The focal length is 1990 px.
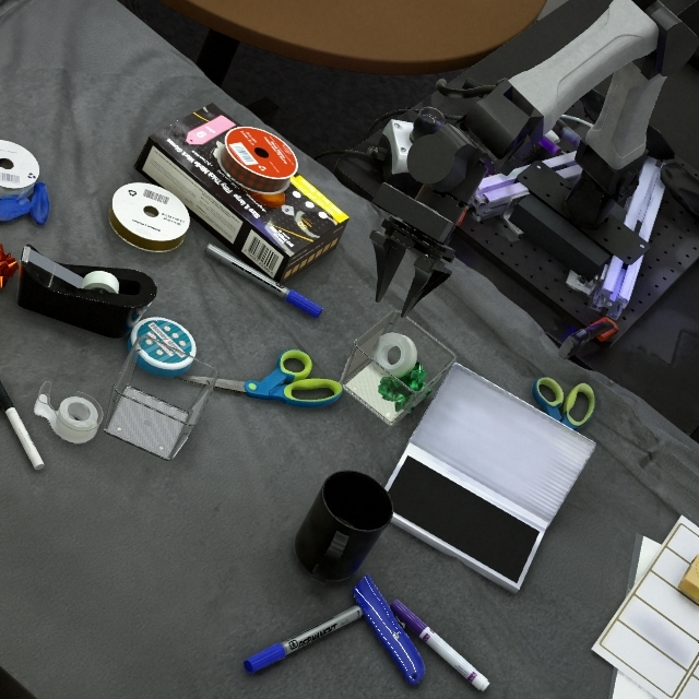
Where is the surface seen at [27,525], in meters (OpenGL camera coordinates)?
(-0.338, -0.185, -2.095)

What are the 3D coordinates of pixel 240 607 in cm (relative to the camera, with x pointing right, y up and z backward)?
(-11.6, -27.6, -212.6)

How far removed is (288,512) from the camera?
7.349 feet

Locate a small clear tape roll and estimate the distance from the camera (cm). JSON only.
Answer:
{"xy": [87, 427], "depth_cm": 218.8}

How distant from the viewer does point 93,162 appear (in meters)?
2.52

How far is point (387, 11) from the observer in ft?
9.88

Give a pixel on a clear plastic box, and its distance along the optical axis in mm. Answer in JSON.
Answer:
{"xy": [365, 387], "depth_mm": 2373}

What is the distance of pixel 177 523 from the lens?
7.121 ft

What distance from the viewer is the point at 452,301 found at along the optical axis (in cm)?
257.7

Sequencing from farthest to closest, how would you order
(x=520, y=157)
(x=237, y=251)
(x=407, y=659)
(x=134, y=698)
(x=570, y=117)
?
(x=570, y=117) > (x=237, y=251) > (x=520, y=157) > (x=407, y=659) > (x=134, y=698)

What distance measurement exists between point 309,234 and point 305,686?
2.082 ft

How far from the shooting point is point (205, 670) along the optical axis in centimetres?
205.6

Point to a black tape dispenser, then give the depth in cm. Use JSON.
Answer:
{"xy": [35, 288], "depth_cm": 227.2}

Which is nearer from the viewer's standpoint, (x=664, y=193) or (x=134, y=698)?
(x=134, y=698)

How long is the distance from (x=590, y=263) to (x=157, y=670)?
93.1cm

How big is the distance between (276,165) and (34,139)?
1.004 ft

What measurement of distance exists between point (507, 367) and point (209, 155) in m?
0.46

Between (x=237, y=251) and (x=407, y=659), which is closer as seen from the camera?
(x=407, y=659)

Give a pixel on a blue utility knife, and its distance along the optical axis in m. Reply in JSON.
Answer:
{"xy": [371, 604], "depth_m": 2.178}

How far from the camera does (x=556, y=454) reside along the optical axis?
7.743 feet

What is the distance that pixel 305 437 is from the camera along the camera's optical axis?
2326 millimetres
